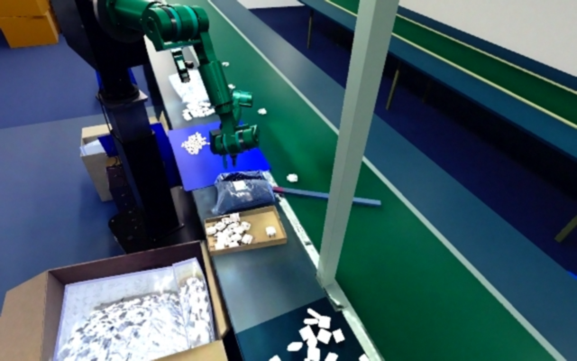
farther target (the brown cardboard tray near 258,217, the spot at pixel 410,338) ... The brown cardboard tray near 258,217
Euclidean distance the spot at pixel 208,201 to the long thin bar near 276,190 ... 0.3 m
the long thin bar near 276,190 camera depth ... 1.4 m
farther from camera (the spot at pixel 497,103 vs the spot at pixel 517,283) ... The spot at pixel 497,103
